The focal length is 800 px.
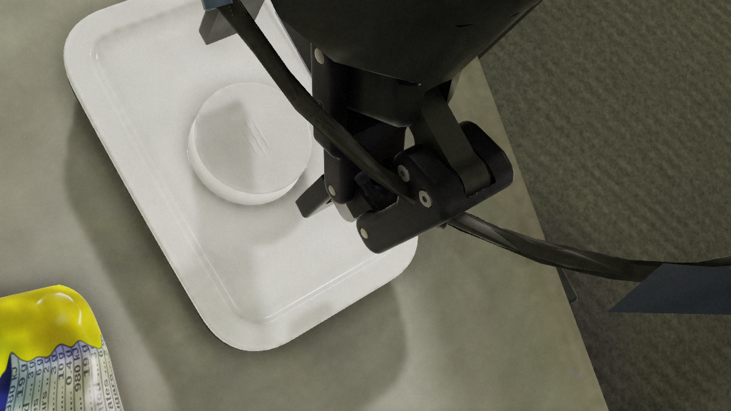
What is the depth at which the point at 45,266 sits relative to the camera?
33.1cm

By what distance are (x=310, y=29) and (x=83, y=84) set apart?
0.555 feet

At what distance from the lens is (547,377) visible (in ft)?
1.306

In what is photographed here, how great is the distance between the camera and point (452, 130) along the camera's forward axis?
8.78 inches

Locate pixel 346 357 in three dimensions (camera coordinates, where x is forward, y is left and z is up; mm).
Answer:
(365, 9, -70)

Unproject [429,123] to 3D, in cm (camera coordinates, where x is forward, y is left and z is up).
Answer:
(22.1, -1.8, 2.3)

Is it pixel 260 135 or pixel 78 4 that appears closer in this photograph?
pixel 260 135

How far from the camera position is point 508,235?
0.230 metres

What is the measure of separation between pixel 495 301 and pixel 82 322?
198mm

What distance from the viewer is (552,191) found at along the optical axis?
3.198 feet

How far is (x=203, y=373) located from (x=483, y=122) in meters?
0.196

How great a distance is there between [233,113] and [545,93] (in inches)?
29.29

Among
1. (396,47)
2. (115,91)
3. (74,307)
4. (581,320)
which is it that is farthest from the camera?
(581,320)

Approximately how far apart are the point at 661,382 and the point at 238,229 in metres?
0.770

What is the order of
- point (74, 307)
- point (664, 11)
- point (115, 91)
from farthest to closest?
1. point (664, 11)
2. point (115, 91)
3. point (74, 307)

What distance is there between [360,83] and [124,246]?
0.540ft

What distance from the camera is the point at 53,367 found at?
29.7cm

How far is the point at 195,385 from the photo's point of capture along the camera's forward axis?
339mm

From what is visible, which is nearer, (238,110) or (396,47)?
(396,47)

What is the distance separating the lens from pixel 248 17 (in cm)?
20.2

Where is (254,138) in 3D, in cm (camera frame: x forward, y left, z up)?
(33.2, 4.6, 2.8)

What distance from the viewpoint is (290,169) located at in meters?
0.334

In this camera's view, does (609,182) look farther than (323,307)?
Yes
